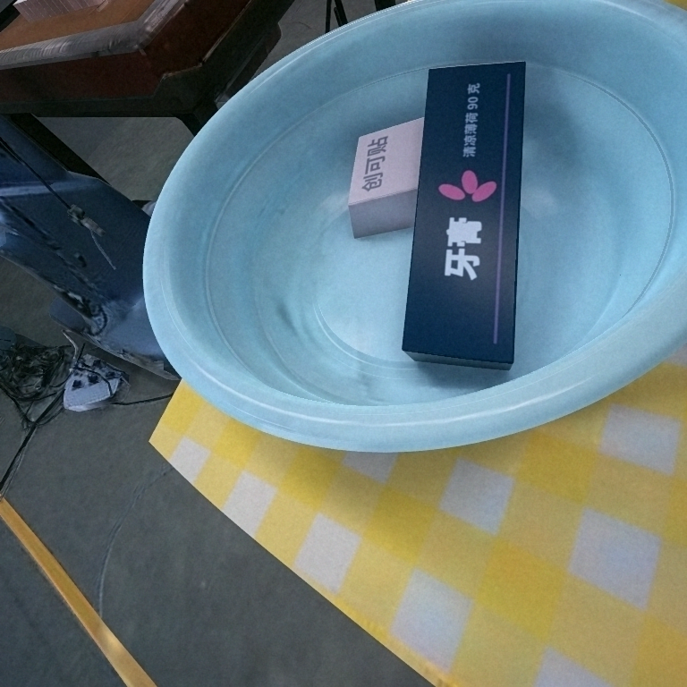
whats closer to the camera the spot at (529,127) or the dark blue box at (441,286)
The dark blue box at (441,286).
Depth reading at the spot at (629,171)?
17 centimetres.
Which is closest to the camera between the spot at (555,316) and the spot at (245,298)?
The spot at (555,316).
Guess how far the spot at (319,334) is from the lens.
23 centimetres.
